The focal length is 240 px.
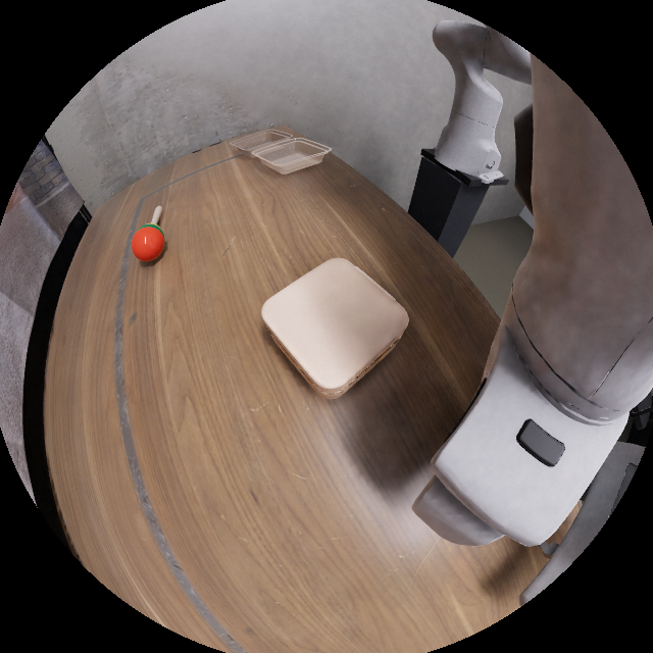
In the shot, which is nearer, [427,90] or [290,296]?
[290,296]

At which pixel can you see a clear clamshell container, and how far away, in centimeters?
(268, 145), 41.8 centimeters

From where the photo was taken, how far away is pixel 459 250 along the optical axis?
1.48 m

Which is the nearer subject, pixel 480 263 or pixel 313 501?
pixel 313 501

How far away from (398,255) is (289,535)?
13.06 inches

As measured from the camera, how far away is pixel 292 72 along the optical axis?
0.43 metres

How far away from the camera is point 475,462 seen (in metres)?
0.06

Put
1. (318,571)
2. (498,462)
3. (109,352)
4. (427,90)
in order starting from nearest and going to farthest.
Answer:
(498,462)
(318,571)
(109,352)
(427,90)

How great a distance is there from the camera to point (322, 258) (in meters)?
0.28

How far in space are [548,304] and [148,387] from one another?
12.79 inches

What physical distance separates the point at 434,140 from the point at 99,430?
149.7cm

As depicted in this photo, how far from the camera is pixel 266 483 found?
0.560 ft

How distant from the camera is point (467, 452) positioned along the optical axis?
0.06m

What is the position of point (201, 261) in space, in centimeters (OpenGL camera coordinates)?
(-17.5, 9.1, -28.9)

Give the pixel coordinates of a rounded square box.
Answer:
(353, 312)

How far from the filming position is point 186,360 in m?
0.22

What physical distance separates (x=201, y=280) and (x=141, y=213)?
347mm

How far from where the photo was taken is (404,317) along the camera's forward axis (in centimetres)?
18.6

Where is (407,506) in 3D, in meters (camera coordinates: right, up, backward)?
(0.072, -0.160, -0.157)
